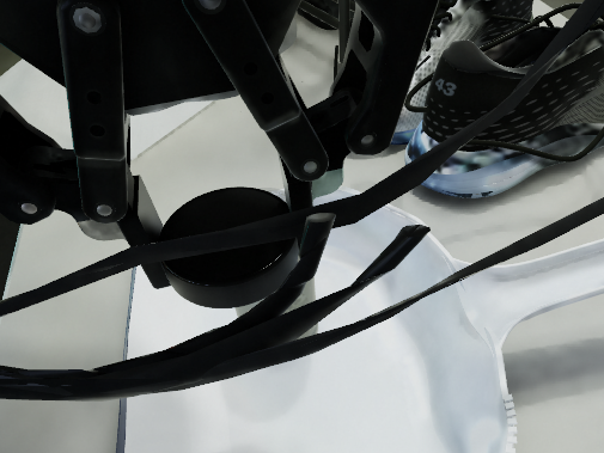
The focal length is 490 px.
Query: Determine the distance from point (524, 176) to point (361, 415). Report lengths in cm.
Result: 23.1
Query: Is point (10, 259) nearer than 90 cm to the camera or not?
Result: No
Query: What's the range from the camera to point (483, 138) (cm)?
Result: 34.8
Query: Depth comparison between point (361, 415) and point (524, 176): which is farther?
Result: point (524, 176)
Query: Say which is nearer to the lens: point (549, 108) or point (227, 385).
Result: point (227, 385)
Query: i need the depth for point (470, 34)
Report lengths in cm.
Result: 42.6
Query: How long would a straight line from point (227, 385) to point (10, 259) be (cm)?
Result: 152.4
